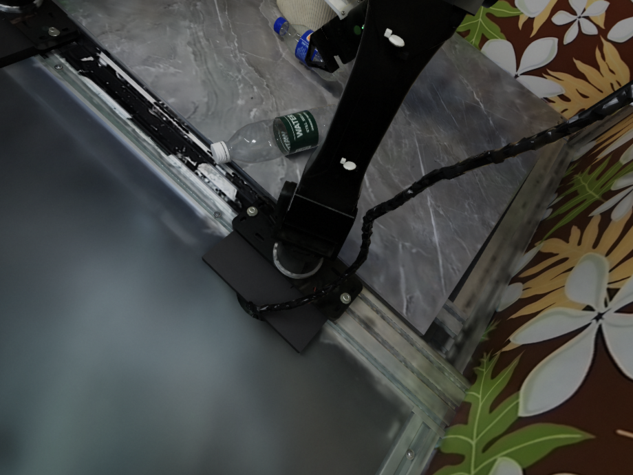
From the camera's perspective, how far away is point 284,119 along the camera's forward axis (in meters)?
0.515

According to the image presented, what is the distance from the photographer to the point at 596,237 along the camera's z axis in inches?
18.48

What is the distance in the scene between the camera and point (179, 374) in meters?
0.402

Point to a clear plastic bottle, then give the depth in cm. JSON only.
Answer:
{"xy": [255, 135], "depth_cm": 49.1}

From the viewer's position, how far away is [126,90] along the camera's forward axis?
0.541 meters

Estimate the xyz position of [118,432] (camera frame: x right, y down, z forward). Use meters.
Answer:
(-0.212, 0.209, 0.369)

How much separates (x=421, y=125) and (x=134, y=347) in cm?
61.7

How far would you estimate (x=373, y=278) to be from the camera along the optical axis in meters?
0.511

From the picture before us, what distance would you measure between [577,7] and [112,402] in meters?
1.069

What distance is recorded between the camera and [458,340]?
552 millimetres

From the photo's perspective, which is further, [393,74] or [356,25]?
[356,25]

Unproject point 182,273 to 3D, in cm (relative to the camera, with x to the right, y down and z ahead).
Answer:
(-17.7, 4.8, 44.8)

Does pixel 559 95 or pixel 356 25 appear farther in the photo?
pixel 559 95

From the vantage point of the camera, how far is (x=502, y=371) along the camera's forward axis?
1.412 ft

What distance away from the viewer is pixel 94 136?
49.6 centimetres

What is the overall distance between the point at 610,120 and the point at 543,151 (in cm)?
20.1

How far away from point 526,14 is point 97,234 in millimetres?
971
